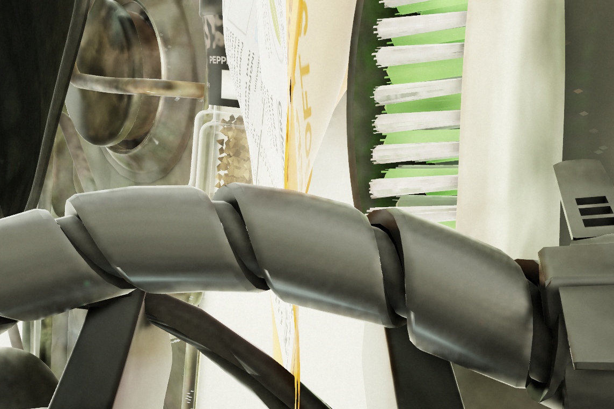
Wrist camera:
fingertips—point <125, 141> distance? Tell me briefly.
Roughly 33.8 cm.
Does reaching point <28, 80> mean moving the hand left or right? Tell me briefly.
Should be left.
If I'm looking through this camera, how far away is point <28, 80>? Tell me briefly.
The depth is 36.3 cm.
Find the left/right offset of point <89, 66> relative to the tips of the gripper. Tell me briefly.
Around 11.7 cm to the left.
